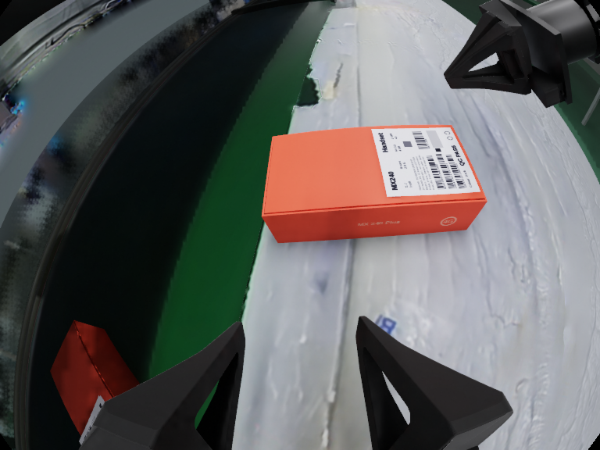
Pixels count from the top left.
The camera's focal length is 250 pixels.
The camera sees the red box at <94, 341> at a depth of 0.188 metres.
The distance between the lens and the surface at <118, 116> is 0.502 metres.
The surface at <148, 278> is at a depth of 0.251 metres.
From the lens, the surface at <126, 319> is about 0.230 metres away.
